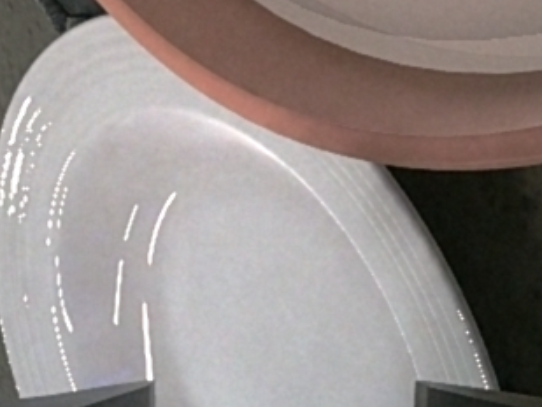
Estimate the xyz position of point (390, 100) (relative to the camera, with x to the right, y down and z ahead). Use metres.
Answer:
(0.020, -0.017, 0.192)

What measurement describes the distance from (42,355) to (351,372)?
132mm

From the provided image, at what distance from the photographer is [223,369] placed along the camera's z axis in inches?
14.86

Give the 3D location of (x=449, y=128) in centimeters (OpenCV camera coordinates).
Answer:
(2.6, -1.1, 17.4)

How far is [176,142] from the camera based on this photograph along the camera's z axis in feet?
1.150

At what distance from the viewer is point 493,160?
0.164 m

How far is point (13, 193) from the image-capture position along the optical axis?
392mm

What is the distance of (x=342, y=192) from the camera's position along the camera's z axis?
0.276m

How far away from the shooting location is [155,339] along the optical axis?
405 millimetres

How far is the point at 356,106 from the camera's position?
0.192 m

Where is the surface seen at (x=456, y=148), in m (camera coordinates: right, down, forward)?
(0.027, -0.008, 0.168)

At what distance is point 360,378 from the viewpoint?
1.085 feet

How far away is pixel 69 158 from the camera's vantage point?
0.367 m
